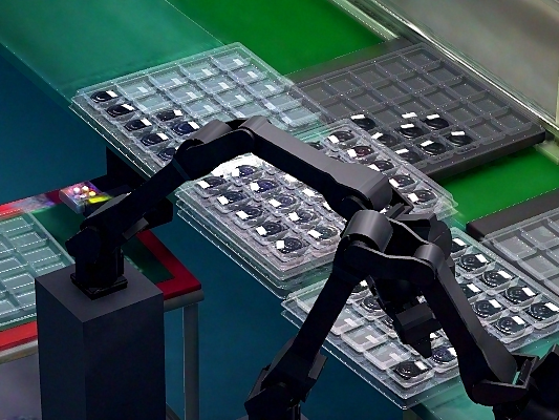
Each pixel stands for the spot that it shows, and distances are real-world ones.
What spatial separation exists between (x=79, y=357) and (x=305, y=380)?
518 mm

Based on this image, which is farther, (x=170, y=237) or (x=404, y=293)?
(x=170, y=237)

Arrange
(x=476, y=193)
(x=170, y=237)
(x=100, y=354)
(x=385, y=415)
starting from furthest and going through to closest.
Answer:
(x=170, y=237)
(x=385, y=415)
(x=476, y=193)
(x=100, y=354)

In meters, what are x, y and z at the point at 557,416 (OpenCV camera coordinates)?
(0.363, 0.269, 3.433)

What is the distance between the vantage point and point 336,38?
4.59 m

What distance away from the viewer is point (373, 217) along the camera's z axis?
3387mm

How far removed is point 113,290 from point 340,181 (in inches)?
20.50

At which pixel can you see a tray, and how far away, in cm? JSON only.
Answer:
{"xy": [421, 82], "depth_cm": 440.5}

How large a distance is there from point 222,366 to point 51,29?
0.81m

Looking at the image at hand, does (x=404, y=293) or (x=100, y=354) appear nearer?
(x=404, y=293)

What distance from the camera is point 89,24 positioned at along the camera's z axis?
461.0 centimetres

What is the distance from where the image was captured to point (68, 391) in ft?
13.03

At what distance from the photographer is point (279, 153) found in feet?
11.77

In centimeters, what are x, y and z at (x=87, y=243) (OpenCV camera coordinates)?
(-28.0, 4.8, 384.2)

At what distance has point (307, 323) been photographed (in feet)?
11.37

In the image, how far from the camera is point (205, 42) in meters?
4.56

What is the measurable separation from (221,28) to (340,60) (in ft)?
0.86

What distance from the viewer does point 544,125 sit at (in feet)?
13.96
